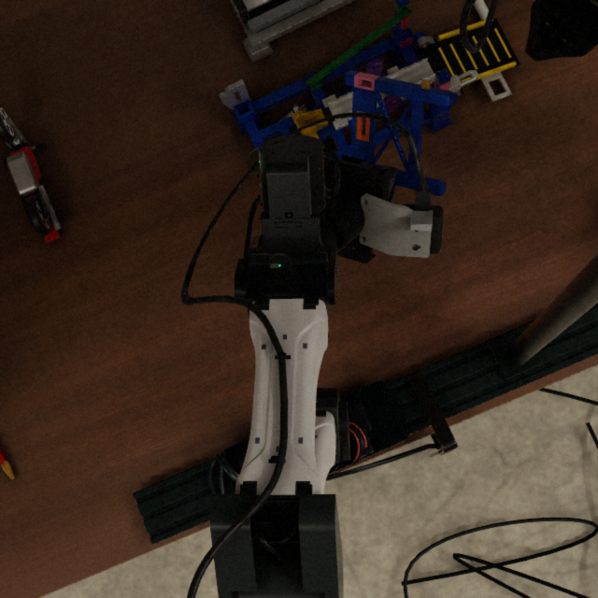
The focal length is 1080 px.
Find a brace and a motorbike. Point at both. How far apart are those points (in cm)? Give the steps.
Brace: at (399, 17), depth ≈ 115.7 cm
Motorbike: at (49, 221), depth ≈ 126.2 cm
Gap in the image plane ≈ 45.0 cm
Depth gap = 126.2 - 115.7 = 10.5 cm
Straight-line distance = sqrt(gap in the image plane^2 + depth gap^2) = sqrt(45.0^2 + 10.5^2) = 46.2 cm
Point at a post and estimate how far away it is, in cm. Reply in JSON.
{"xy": [439, 82], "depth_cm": 112.6}
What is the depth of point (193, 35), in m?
1.307
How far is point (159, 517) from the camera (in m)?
1.193
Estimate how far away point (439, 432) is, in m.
1.151
